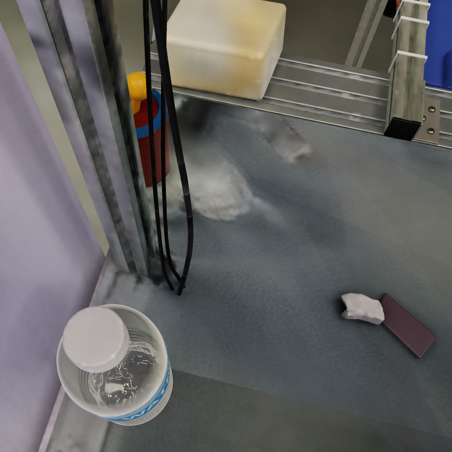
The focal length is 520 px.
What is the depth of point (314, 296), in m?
0.485
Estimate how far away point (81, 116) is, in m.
0.285
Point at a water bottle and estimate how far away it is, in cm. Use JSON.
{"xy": [107, 369], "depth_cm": 25.6}
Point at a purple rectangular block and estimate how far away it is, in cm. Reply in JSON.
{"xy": [408, 327], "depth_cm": 47.2}
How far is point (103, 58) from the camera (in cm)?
24.0
